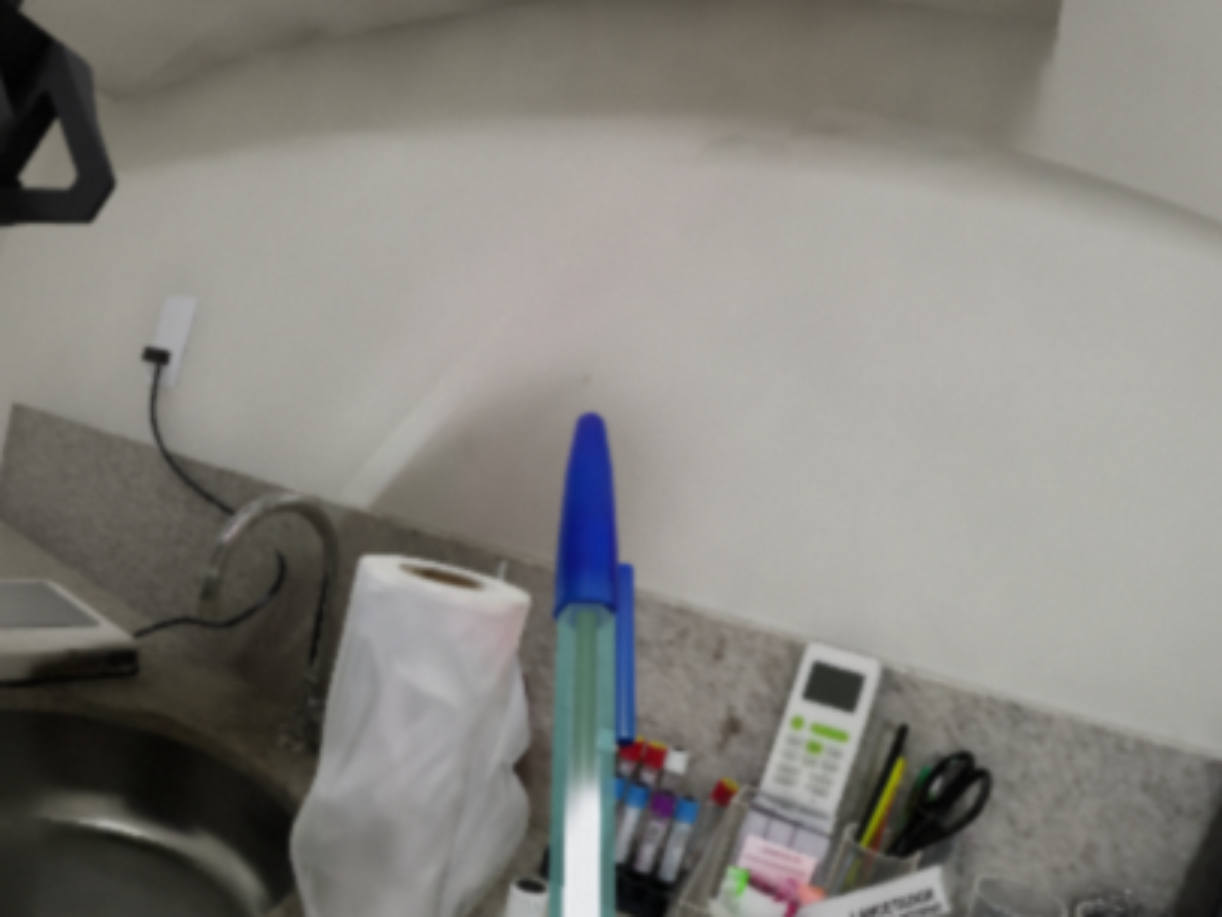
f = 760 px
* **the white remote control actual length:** 113 millimetres
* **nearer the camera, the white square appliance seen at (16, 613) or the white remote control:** The white remote control
